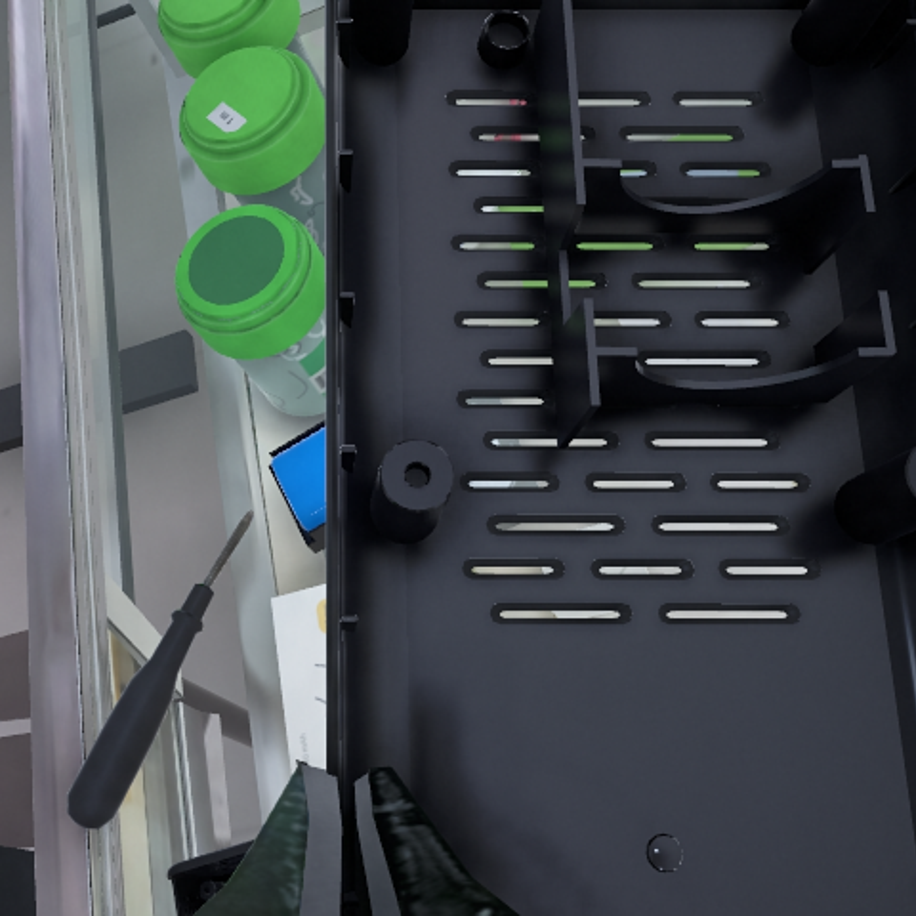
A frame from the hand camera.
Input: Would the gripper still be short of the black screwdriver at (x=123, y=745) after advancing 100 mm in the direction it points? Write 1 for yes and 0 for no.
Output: 1
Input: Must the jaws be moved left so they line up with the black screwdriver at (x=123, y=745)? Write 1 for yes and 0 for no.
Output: 1
